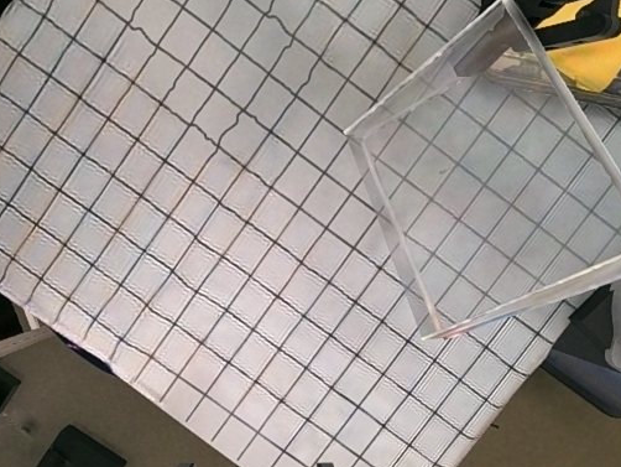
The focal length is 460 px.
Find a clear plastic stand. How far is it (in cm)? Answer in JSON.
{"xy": [480, 247], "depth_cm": 30.8}
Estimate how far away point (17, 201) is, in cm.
51.9
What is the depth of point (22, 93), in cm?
50.7
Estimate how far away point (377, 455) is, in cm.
54.8
